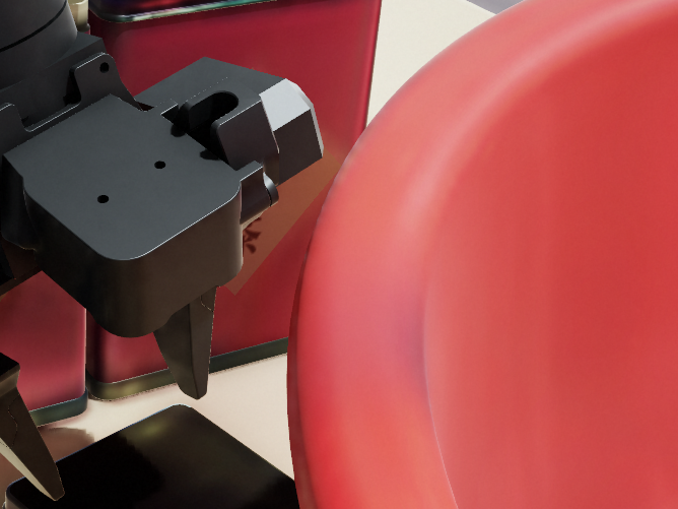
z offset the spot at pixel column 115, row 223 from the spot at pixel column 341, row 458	12.3 cm
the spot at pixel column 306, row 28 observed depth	61.0 cm
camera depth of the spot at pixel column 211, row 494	58.7 cm
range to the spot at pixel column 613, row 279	53.8 cm
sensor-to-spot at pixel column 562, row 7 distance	48.6 cm
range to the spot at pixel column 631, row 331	55.5 cm
